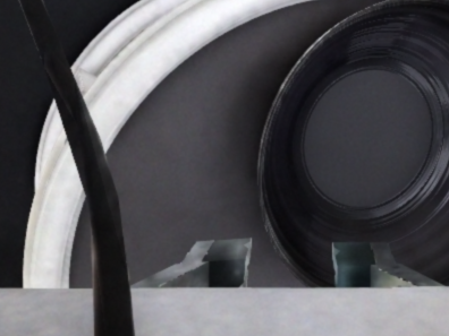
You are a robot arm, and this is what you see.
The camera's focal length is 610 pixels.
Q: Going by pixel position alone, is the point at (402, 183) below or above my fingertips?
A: Above
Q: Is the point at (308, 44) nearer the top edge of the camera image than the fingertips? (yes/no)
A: Yes
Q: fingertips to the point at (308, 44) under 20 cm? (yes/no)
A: Yes
